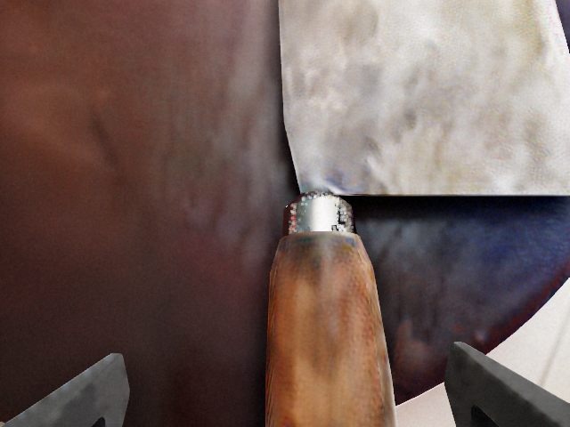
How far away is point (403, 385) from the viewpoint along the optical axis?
13.2 cm

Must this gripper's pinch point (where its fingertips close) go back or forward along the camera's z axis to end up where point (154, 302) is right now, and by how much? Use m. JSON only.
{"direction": "forward", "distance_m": 0.031}

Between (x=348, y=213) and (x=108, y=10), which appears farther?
(x=108, y=10)

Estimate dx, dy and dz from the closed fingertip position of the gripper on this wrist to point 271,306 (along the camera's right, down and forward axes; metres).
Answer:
(-0.004, -0.014, 0.010)

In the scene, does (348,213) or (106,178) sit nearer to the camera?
(348,213)

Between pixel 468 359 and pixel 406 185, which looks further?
pixel 406 185

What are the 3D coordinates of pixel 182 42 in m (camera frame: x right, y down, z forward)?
(-0.041, -0.069, 0.168)

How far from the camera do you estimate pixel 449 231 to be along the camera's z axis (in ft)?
0.479

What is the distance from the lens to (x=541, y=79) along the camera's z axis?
0.152 m

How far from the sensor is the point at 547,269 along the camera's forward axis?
0.142 meters

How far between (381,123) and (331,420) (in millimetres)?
95

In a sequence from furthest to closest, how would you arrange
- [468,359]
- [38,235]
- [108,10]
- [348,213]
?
1. [108,10]
2. [38,235]
3. [348,213]
4. [468,359]

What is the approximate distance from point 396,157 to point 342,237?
40 mm

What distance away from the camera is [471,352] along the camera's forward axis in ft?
0.317

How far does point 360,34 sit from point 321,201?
0.074 metres

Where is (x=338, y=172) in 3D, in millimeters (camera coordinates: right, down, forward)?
(18, -14, 139)

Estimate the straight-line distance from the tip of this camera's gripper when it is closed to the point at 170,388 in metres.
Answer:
0.046

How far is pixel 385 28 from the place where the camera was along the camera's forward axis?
6.21 inches

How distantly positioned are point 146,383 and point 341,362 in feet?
0.219

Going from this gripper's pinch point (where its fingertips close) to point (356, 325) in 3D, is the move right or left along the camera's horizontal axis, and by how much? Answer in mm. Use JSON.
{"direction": "right", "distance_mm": 18}

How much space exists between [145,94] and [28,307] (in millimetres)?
86

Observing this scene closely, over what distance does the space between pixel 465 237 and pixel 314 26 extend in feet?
0.312

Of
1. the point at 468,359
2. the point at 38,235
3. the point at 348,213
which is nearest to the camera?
the point at 468,359

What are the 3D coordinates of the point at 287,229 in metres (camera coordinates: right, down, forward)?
(0.001, 0.005, 0.125)

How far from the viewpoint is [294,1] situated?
0.529 ft

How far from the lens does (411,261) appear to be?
0.143 metres

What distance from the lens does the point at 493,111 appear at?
0.147 m
